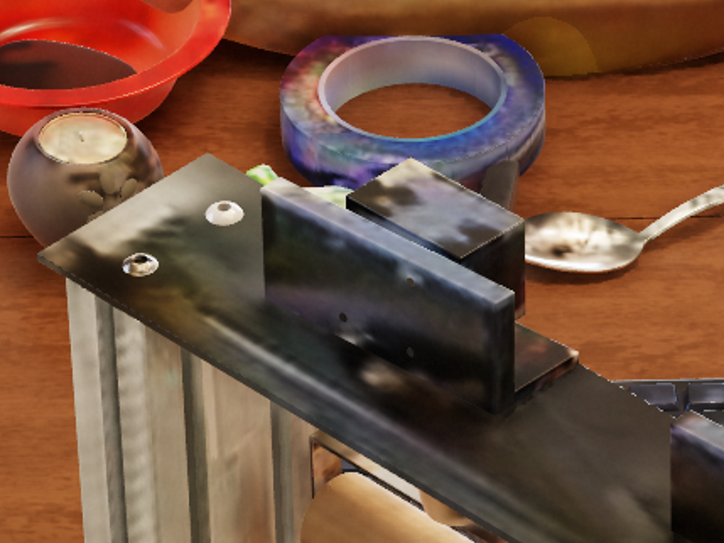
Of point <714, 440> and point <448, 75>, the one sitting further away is point <448, 75>.
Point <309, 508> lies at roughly 186 cm from the camera.
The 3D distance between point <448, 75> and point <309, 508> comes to 51 cm.
